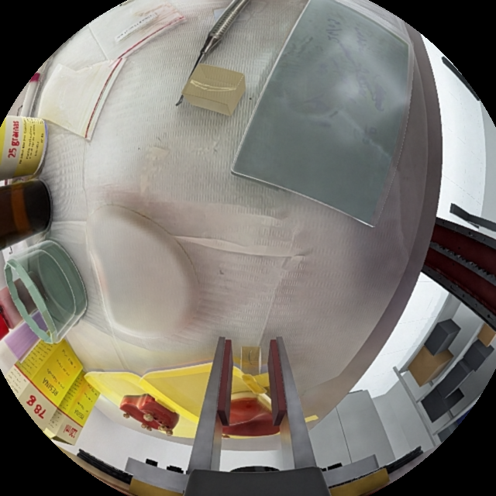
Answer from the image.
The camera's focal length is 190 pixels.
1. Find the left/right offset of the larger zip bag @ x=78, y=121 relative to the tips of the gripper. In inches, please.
Left 4 in.
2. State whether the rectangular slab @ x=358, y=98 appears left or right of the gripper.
Right.
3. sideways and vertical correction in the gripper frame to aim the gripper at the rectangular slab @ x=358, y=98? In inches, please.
Right 2 in, up 5 in.
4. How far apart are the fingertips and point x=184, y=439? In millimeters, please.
About 388 mm.
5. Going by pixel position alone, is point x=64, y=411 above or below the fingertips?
Below.
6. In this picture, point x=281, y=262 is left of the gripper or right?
Right.
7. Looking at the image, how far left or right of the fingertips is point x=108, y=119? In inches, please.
Left 3 in.
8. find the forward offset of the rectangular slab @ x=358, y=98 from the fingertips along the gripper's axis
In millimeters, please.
About 7 mm.
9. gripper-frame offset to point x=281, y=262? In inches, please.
Right 1 in, up 2 in, forward 1 in.
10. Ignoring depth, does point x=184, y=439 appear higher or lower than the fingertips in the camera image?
Lower.
